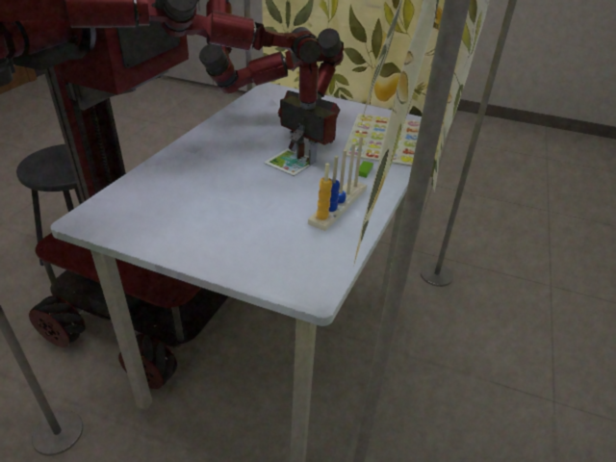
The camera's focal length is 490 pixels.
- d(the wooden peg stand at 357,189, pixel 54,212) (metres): 1.75
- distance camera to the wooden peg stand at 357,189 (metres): 1.23
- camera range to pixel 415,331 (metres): 1.86
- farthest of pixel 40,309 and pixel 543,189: pixel 543,189
